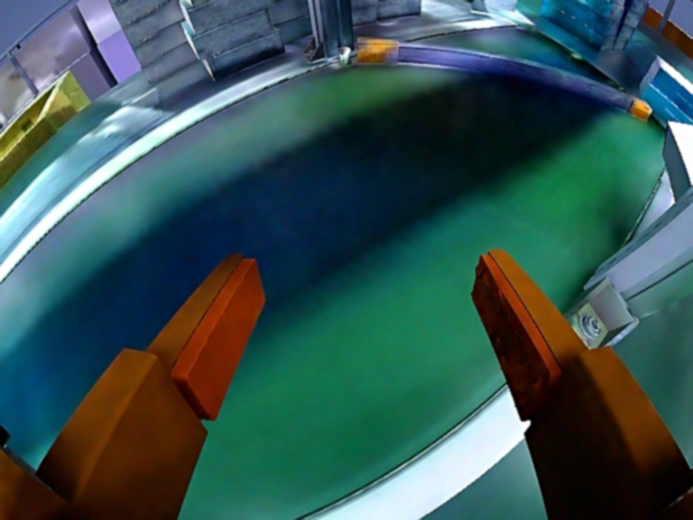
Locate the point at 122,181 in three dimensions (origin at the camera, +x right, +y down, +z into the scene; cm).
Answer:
(-26.0, -9.1, 27.5)

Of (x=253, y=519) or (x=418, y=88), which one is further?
(x=418, y=88)

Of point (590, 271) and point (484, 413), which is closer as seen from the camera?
point (484, 413)

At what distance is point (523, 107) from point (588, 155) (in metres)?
0.096

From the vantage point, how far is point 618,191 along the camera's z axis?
0.229 m

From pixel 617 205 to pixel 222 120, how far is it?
44.4 centimetres

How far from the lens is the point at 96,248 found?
0.237m

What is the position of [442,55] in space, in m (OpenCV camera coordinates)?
(0.124, -0.264, 0.314)

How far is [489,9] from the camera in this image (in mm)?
438

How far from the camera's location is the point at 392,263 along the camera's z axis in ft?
0.689

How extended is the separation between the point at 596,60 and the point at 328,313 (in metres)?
0.677

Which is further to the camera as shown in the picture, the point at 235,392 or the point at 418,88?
the point at 418,88

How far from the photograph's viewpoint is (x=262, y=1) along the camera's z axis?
279 millimetres

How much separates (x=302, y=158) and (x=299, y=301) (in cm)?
13.3

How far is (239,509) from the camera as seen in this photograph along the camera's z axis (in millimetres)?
140

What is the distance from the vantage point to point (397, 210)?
229 mm

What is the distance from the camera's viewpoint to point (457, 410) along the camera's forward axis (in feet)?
0.538
